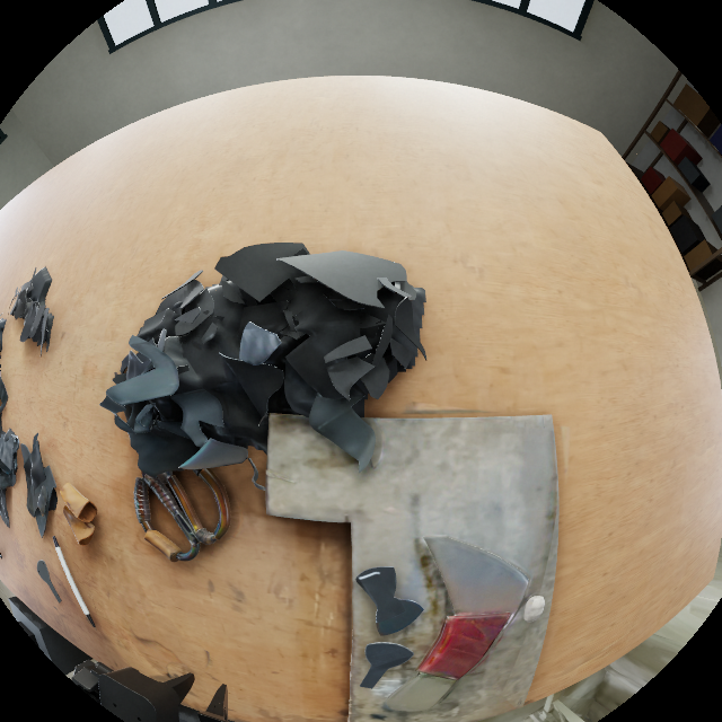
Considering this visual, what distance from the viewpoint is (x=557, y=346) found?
0.29 meters

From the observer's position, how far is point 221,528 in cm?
22.2

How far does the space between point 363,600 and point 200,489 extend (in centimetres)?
18.6

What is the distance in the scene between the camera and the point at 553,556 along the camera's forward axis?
21.0 centimetres

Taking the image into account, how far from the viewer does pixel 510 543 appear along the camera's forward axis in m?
0.22

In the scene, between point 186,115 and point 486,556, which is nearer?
point 486,556

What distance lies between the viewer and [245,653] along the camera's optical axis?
187 millimetres

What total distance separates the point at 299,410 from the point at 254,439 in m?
0.06

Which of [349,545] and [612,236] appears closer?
[349,545]

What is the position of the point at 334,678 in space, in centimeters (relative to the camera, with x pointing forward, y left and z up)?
(18.1, 2.8, -33.2)

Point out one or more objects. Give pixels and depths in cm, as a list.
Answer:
- grey stone slab (475,472): 23.9 cm
- curled leather sleeve (75,504): 20.0 cm

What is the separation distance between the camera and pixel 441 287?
0.31 metres

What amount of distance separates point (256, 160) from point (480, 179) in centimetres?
34.9

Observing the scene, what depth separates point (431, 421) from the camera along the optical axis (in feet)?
0.83

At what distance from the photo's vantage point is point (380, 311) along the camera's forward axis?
0.884ft

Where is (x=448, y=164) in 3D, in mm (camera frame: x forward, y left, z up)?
(376, -135, 304)

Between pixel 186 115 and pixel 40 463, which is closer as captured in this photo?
pixel 40 463

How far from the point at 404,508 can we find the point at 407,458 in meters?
0.04
